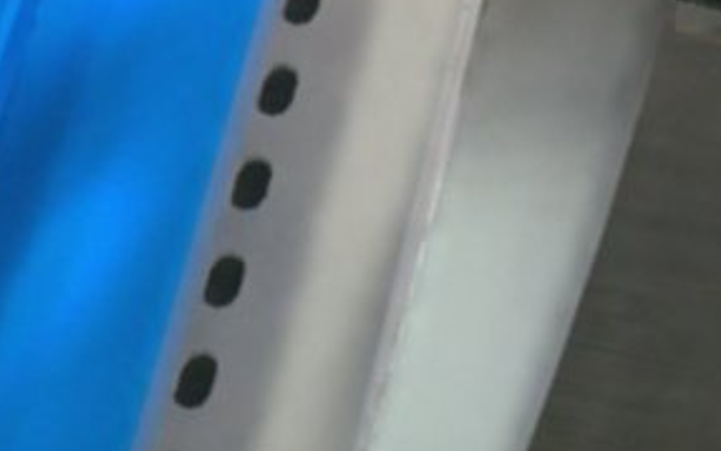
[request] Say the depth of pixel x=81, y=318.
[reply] The camera is separated from pixel x=81, y=318 by 61 cm.
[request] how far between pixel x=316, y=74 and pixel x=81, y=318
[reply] The estimated distance from pixel x=81, y=318 to pixel x=316, y=74 is 8 cm.
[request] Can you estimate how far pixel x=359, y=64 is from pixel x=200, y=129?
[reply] Pixel x=359, y=64 lies at a distance from pixel x=200, y=129 of about 6 cm.
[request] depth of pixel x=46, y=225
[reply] By my estimate, pixel x=46, y=225 is 64 cm from the camera.
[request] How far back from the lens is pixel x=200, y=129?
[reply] Measured from the camera, pixel x=200, y=129 is 62 cm away.
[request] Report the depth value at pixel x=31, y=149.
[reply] From the lens, pixel x=31, y=149 is about 66 cm away.
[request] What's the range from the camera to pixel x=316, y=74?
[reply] The distance between the lens and pixel x=316, y=74 is 68 cm.
